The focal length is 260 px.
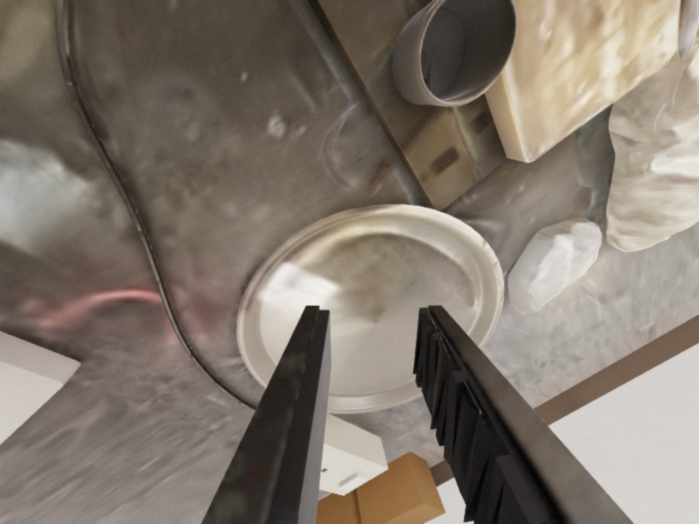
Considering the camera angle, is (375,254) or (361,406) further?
(361,406)

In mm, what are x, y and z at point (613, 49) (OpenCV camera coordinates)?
(157, -127, 154)

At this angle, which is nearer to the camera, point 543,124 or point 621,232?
point 543,124

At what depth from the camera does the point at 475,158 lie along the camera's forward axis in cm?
19.2

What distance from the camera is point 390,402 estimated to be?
0.32m

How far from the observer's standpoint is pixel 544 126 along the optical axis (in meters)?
0.17

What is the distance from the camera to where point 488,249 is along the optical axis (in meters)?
0.23

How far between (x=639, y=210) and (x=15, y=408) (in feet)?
1.81

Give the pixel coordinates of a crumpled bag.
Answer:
(565, 246)

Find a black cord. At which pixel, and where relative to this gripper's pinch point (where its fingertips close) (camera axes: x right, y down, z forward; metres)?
(74,95), offset (-0.155, -0.112, 0.065)

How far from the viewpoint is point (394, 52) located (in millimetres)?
152

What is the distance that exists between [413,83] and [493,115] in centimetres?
7.9

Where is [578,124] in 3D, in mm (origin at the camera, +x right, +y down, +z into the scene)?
(153, -92, 173)

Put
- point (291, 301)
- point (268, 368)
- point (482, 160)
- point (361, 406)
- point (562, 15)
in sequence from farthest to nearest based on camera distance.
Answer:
point (361, 406), point (268, 368), point (291, 301), point (482, 160), point (562, 15)

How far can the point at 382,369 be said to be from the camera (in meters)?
0.30

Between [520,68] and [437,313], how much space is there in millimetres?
169

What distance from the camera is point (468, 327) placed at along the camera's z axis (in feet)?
0.96

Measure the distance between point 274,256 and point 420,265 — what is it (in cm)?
13.0

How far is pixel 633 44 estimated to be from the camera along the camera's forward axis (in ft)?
0.51
